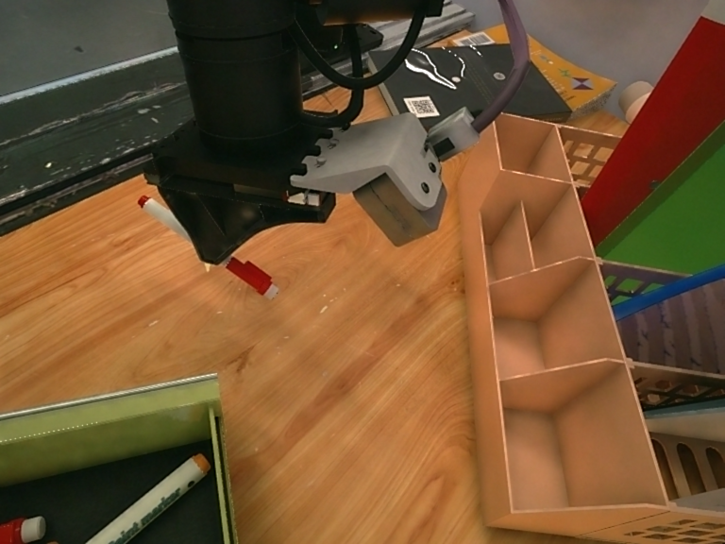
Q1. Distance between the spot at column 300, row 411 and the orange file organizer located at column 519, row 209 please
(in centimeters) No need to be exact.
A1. 24 cm

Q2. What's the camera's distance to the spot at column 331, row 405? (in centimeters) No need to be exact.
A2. 33 cm

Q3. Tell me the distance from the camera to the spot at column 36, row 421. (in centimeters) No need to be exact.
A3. 22 cm

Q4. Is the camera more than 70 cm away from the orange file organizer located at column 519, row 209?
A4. nope

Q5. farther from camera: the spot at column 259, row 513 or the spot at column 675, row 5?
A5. the spot at column 675, row 5

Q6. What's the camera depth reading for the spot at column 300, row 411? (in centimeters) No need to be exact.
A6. 32 cm

